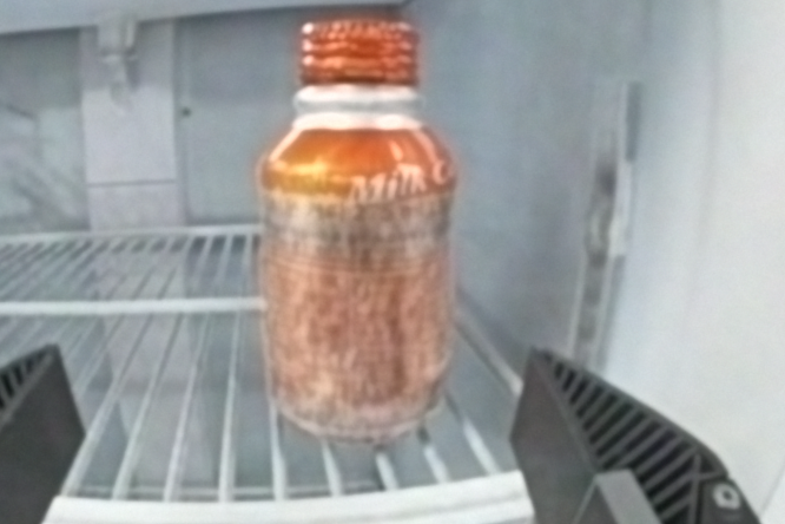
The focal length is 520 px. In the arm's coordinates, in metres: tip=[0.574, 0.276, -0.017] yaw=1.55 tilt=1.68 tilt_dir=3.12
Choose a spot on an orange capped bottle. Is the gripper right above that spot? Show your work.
Orange capped bottle: at (376, 247)
Going straight down, the gripper lands at: (300, 500)
Error right in the image ≈ 0.021 m
Error up in the image ≈ 0.022 m
Image right, in the arm's axes = (cos(yaw), sin(yaw)) = (cos(1.55), sin(1.55)) = (0.021, 1.000)
Image up, in the arm's axes = (-sin(yaw), cos(yaw)) = (-1.000, 0.021)
Move = error right × image right + error up × image up = 0.021 × (0.021, 1.000) + 0.022 × (-1.000, 0.021) = (-0.022, 0.021) m
Target = tip + move = (0.574, 0.276) + (-0.022, 0.021) = (0.552, 0.297) m
Length of the move = √((-0.022)² + 0.021²) = 0.030 m
Lined up (within 0.02 m)? 0.030 ≥ 0.02, so no
